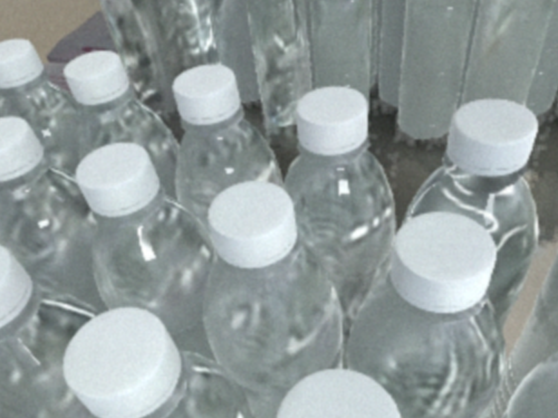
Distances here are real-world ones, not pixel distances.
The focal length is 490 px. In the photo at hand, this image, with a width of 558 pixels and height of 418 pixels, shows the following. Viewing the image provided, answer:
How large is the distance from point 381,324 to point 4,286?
119 millimetres

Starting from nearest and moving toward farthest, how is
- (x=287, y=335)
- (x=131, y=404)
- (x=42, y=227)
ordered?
(x=131, y=404)
(x=287, y=335)
(x=42, y=227)

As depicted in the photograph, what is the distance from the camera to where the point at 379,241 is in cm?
22.1

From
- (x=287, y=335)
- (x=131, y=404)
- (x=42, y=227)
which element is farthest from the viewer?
(x=42, y=227)

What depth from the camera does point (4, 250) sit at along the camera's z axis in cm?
15.9

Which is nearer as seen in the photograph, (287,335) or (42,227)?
(287,335)

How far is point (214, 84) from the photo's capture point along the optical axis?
8.68 inches

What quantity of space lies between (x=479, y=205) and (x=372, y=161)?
1.93 inches

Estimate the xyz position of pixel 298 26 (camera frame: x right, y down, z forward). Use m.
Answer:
(0.018, -0.171, 0.490)

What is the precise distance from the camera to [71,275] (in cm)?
23.4

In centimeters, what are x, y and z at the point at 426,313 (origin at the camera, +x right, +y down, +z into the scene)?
(4.4, 3.1, 14.4)

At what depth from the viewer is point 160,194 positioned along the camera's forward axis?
19.9cm

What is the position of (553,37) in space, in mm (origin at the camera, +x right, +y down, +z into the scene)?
(245, -151, 461)

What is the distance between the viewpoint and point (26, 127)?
0.697 ft

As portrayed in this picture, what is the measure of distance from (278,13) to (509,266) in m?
0.357

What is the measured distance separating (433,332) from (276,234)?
5.6 centimetres

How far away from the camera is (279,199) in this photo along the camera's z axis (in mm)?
162

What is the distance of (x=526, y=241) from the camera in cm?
19.3

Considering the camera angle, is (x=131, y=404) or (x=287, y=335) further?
(x=287, y=335)

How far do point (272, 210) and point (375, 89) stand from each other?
1.559 ft

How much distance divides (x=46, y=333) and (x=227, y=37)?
44.8 centimetres

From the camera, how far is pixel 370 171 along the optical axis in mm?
212
